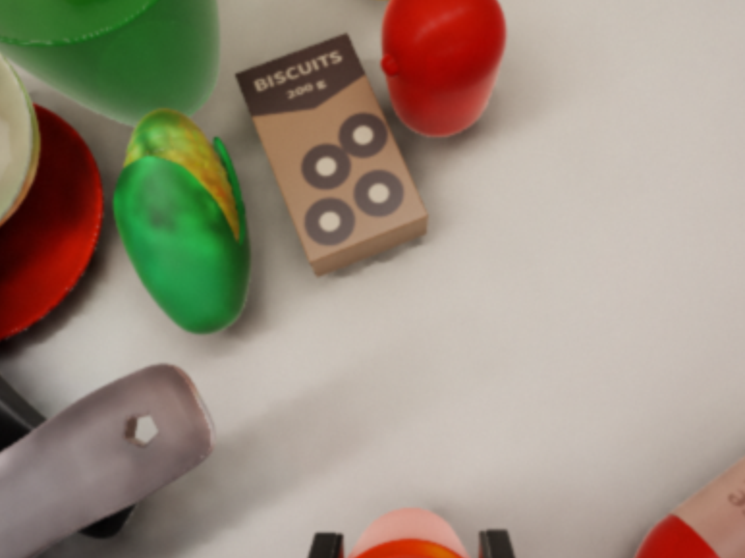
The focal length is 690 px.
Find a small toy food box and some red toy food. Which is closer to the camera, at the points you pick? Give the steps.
Small toy food box: at (331, 143), depth: about 24.0 cm
Red toy food: at (437, 72), depth: about 21.0 cm
Comparison: 21.0 < 24.0
Answer: red toy food
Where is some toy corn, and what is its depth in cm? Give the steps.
Location: (205, 250)
Edge pixels: (154, 110), (210, 333)
Apparent span = sqrt((210 - 154)^2 + (333 - 110)^2) = 230 px
True span: about 7.6 cm
Depth = focal length * true span / apparent span = 690 * 7.6 / 230 = 22.8 cm
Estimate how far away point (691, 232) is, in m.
0.253
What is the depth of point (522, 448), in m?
0.234
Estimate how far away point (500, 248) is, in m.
0.252
